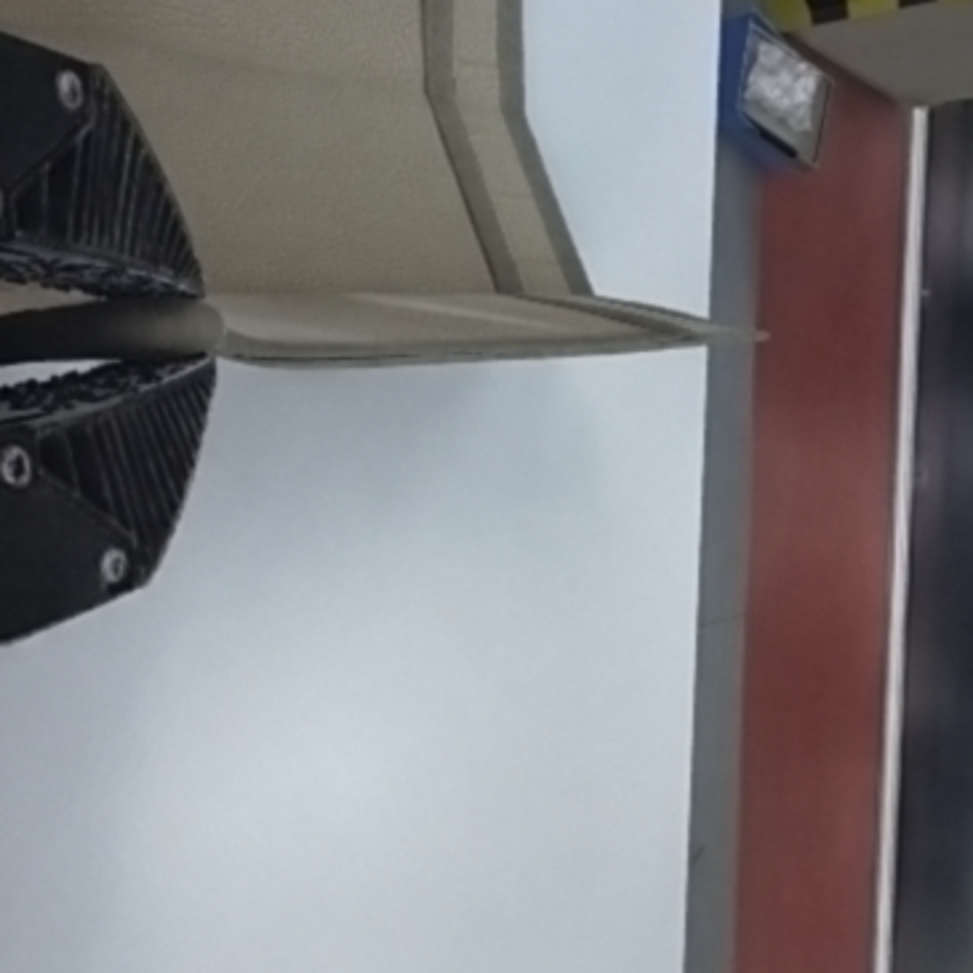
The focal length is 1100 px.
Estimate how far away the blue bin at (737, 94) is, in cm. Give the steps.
Physical span ≈ 19.7 cm
Edges: (733, 136), (804, 58)
Span in the image = √((804 - 733)² + (136 - 58)²) = 105 px
Distance = focal length · physical span / span in the image = 1100 · 19.7 / 105 = 206.4 cm
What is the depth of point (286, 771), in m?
0.388
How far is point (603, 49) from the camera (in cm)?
51.2
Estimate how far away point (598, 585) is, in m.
0.532
